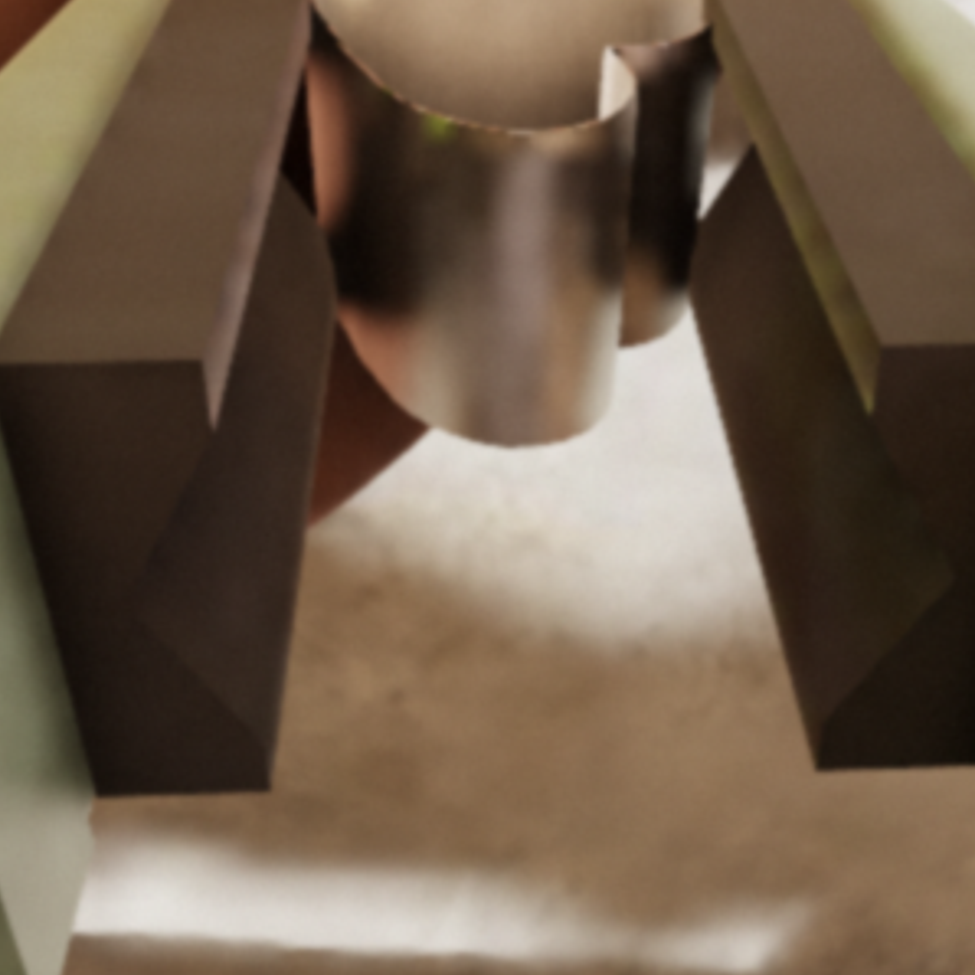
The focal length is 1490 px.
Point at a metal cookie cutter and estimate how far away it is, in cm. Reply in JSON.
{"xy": [570, 233], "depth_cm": 8.3}
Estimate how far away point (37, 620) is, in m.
0.057
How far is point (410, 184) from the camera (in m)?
0.083
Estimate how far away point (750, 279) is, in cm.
9.0
